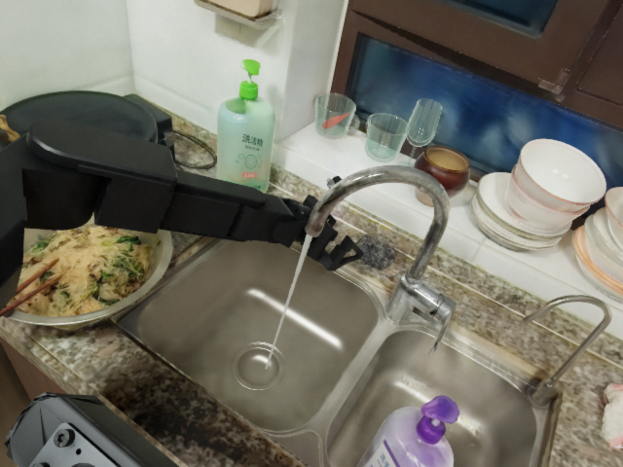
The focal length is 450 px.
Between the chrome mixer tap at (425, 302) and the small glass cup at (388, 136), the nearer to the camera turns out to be the chrome mixer tap.
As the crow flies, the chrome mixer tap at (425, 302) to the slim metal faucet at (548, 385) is 23.9 centimeters.
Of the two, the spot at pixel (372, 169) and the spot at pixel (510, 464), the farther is the spot at pixel (510, 464).
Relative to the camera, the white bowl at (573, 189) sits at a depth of 83.1 centimeters.
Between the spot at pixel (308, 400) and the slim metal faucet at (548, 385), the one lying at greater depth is the spot at pixel (308, 400).
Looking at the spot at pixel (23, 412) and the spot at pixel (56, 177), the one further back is the spot at pixel (56, 177).
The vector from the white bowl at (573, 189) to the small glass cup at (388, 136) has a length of 36.5 centimeters.
